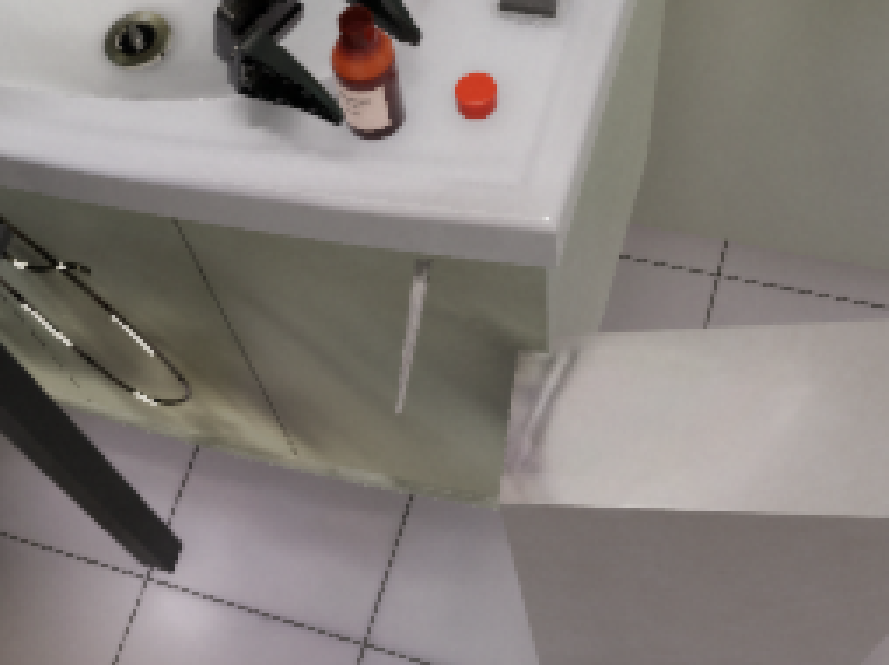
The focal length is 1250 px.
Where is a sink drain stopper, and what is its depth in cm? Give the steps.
Pixel: (134, 29)
Opposite edges: (112, 65), (160, 17)
Size in the image = sqrt((160 - 112)**2 + (65 - 17)**2) = 68 px
True size ~ 6.3 cm
Depth = focal length * true size / size in the image = 1250 * 6.3 / 68 = 115.8 cm
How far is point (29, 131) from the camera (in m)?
0.914
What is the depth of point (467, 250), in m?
0.850
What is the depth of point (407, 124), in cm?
86.1
